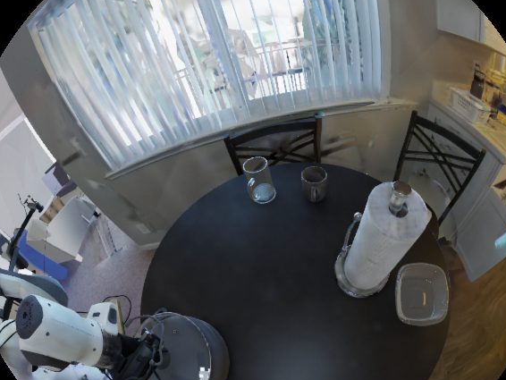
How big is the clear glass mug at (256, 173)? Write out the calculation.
Actual size: about 17.3 cm
Edge pixels: (252, 157), (265, 202)
Size in pixels = sqrt((265 - 252)^2 + (202 - 157)^2) = 47 px
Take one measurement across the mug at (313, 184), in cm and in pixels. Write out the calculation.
Actual size: about 8.2 cm
Edge pixels: (302, 184), (326, 184)
Size in pixels = 326 - 302 = 24 px
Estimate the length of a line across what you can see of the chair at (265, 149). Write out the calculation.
Actual size: about 45.2 cm
Edge pixels: (229, 157), (320, 138)
Size in pixels = sqrt((320 - 229)^2 + (157 - 138)^2) = 93 px
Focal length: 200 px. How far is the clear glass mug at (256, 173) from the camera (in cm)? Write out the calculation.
Distance = focal length * actual size / size in pixels = 200 * 17.3 / 47 = 73.6 cm
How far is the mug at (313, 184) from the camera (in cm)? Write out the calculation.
Distance = focal length * actual size / size in pixels = 200 * 8.2 / 24 = 68.3 cm
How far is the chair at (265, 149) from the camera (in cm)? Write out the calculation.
Distance = focal length * actual size / size in pixels = 200 * 45.2 / 93 = 97.2 cm
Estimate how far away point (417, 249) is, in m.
0.504
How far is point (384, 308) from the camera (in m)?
0.430
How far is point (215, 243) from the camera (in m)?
0.706
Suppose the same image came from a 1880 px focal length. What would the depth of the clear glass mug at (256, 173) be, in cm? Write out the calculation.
Distance = focal length * actual size / size in pixels = 1880 * 17.3 / 47 = 692.0 cm
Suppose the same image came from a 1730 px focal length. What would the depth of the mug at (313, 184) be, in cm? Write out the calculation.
Distance = focal length * actual size / size in pixels = 1730 * 8.2 / 24 = 591.1 cm
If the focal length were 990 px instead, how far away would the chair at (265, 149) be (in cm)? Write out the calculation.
Distance = focal length * actual size / size in pixels = 990 * 45.2 / 93 = 481.2 cm
